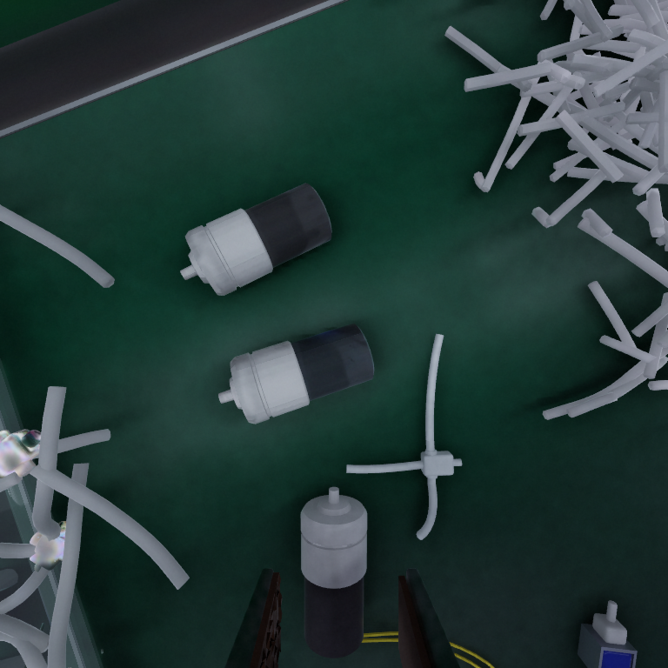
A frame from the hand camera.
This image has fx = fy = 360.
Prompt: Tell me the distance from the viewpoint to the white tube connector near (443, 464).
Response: About 15.6 centimeters.

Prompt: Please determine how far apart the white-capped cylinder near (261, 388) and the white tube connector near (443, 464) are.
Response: About 8.5 centimeters.

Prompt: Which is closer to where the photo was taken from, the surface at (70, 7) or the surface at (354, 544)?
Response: The surface at (354, 544).

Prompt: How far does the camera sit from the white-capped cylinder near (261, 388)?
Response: About 13.0 centimeters.

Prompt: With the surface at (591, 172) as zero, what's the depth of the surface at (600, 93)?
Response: About -2.3 centimeters.

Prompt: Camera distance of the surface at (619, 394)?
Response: About 14.3 centimeters.

